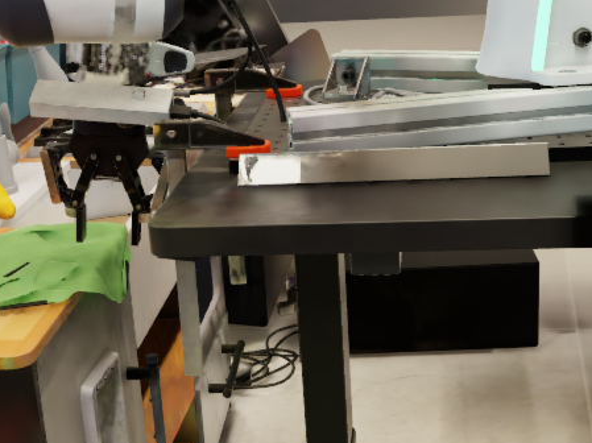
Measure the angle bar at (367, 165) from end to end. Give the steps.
True size ≈ 25.9 cm
Endpoints: (238, 171), (548, 159)
Size in pixels = √((548 − 238)² + (171 − 159)²) = 310 px
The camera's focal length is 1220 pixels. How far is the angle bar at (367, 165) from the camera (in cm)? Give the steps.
Depth = focal length × true size ÷ size in pixels = 1220 × 25.9 ÷ 310 = 101.9 cm
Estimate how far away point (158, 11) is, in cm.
109.3
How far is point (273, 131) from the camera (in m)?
1.182
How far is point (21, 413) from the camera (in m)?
1.156
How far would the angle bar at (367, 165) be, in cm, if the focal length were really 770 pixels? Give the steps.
Depth = focal length × true size ÷ size in pixels = 770 × 25.9 ÷ 310 = 64.3 cm
